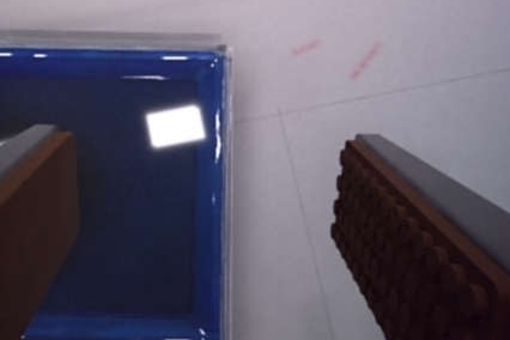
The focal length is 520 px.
How far is pixel (338,279) from the tool's pointing line, up or down, in the wrist camera image? Answer: 0.042 meters down
Determine if pixel (338,279) is positioned left of the end effector. (yes/no) Answer: no
Along the approach direction, how far must the gripper still advance to reach pixel (338,279)? Answer: 0.038 meters
